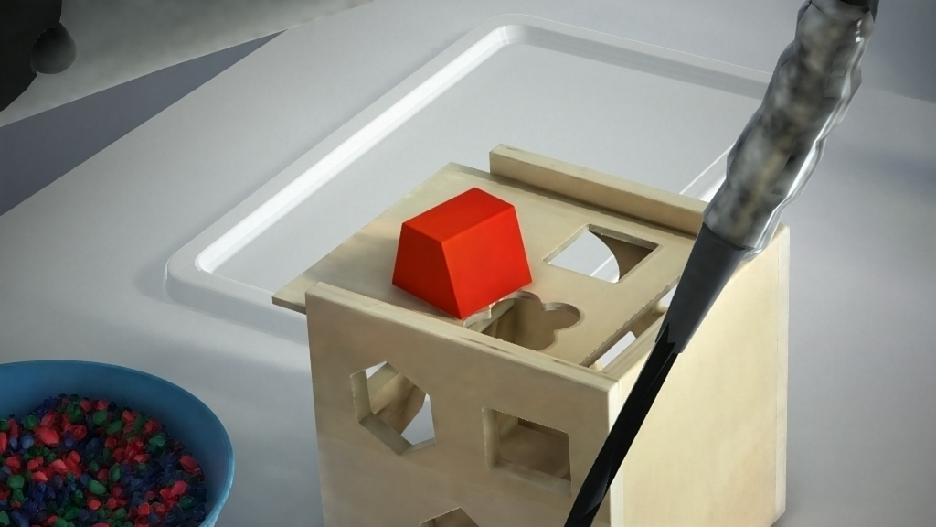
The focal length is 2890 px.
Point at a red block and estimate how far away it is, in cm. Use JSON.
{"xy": [480, 265], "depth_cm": 113.1}
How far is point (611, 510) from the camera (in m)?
1.087
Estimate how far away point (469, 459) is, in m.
1.118
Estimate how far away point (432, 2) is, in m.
1.674
